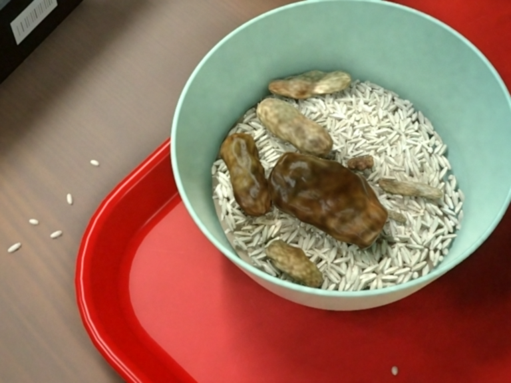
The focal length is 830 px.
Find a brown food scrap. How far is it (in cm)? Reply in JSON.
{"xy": [238, 149], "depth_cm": 30.8}
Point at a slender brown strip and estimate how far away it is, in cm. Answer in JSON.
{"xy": [424, 191], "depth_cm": 30.8}
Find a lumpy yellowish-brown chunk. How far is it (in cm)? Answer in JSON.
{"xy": [276, 253], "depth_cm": 29.0}
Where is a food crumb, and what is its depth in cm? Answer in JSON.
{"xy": [357, 163], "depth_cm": 30.6}
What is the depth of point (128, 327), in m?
0.304
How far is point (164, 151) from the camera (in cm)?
32.4
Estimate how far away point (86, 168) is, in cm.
34.5
